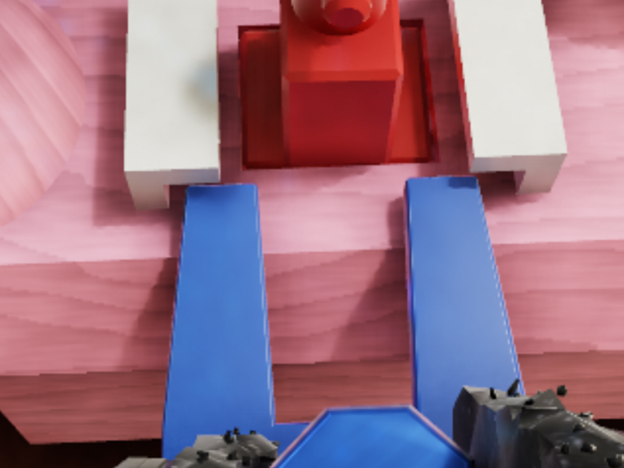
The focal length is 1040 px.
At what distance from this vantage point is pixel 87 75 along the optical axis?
0.333ft

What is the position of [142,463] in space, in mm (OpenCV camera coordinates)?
(-11, 15, 69)

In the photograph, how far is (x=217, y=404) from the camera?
0.084 m

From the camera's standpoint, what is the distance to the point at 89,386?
102 mm

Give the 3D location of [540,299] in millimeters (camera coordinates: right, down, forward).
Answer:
(21, 6, 97)

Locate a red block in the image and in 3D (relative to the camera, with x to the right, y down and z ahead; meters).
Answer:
(331,18), at (0.001, -0.016, 0.078)

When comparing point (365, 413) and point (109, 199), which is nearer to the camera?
point (365, 413)

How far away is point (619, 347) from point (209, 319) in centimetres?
4.0

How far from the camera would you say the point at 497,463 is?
5.8 centimetres

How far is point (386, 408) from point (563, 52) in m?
0.055

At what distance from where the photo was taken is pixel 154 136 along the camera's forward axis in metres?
0.090

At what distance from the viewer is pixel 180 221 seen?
0.095 metres

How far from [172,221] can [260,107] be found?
15 mm

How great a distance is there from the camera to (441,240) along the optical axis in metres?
0.090

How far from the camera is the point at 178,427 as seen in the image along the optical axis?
0.083 m

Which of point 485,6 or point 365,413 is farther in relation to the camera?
point 485,6

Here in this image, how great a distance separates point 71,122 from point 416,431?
53 mm

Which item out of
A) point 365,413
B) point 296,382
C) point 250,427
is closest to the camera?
point 365,413
